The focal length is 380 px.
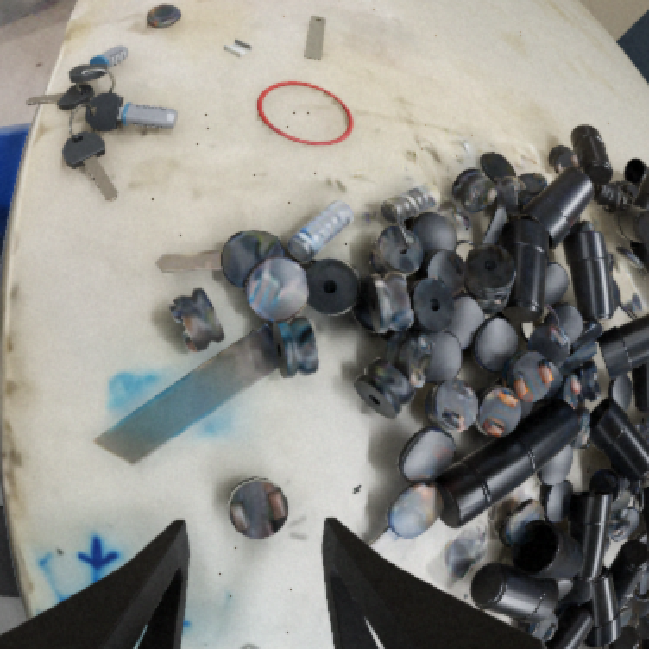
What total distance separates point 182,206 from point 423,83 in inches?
6.84

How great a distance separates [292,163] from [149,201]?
0.065 meters

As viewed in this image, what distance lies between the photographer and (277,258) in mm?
134

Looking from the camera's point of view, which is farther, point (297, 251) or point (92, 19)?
point (92, 19)

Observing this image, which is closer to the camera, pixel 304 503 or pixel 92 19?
pixel 304 503

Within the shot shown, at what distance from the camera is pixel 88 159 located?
0.136m

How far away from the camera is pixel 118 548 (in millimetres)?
106

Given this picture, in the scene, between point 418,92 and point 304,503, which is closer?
point 304,503

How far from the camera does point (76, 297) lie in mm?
125

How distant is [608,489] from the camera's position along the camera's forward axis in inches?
6.12

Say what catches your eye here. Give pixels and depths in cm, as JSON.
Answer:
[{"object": "black cylinder", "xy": [620, 352], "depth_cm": 16.0}, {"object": "round fitting", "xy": [251, 499], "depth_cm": 11.4}, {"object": "small fitting", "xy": [337, 275], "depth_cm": 13.4}]

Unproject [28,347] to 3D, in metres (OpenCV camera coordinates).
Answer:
(-0.112, 0.005, 0.115)

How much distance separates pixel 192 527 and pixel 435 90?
0.883 ft

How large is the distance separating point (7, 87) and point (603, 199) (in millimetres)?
1725

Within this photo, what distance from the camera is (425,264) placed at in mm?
152

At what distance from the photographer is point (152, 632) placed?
6.6cm

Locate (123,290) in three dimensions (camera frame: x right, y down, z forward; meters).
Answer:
(-0.075, -0.015, 0.131)

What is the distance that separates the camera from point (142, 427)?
0.119 meters
